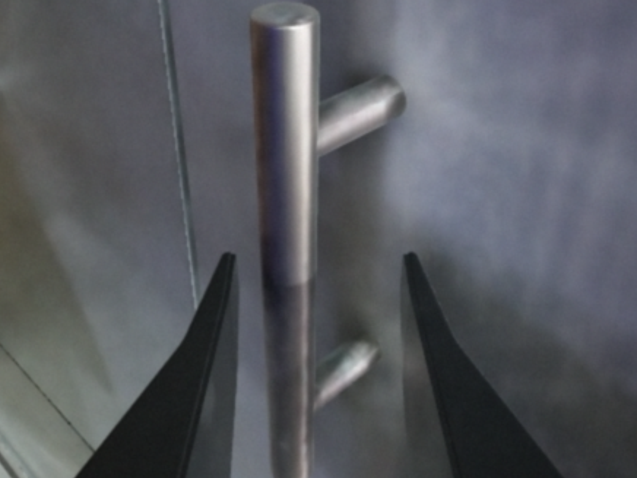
Out of the surface at (273,391) and the surface at (370,92), which is closer in?
[a] the surface at (273,391) [b] the surface at (370,92)
b
Report the depth value at the surface at (631,301).
[a] 216 mm [b] 346 mm [c] 84 mm [d] 135 mm
d
the depth at the surface at (224,388)?
[a] 282 mm [b] 150 mm [c] 529 mm
b
